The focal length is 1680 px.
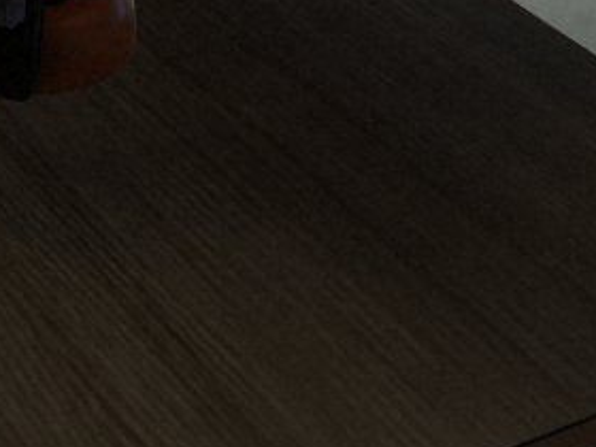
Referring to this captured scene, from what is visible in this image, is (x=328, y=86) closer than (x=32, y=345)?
No

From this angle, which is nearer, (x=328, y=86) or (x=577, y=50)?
(x=328, y=86)

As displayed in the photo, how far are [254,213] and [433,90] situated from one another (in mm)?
109

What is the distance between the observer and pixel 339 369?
458 millimetres

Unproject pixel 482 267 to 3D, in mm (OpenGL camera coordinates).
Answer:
(55, -13, -508)

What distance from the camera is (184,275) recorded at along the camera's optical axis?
48.3cm

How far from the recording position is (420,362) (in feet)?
1.53

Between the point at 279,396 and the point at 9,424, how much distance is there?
0.236 ft

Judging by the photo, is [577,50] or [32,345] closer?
[32,345]

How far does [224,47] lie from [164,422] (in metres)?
0.20

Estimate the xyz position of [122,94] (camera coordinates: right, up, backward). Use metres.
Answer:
(-0.059, 0.043, -0.562)

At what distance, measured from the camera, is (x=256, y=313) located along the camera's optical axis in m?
0.47

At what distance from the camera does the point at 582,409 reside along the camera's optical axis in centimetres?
45.9

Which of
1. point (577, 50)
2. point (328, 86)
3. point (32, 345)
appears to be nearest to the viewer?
point (32, 345)

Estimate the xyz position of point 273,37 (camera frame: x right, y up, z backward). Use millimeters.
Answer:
(-9, 68, -610)

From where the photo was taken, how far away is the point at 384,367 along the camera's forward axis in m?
0.46

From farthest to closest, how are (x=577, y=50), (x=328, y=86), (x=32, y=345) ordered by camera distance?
1. (x=577, y=50)
2. (x=328, y=86)
3. (x=32, y=345)

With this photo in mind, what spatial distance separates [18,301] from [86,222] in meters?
0.04

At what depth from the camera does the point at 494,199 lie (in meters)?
0.54

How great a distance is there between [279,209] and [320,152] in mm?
39

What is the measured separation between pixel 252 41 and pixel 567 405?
8.08 inches

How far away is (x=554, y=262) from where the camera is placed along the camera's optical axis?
1.689 ft

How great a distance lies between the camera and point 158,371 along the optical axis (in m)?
0.45
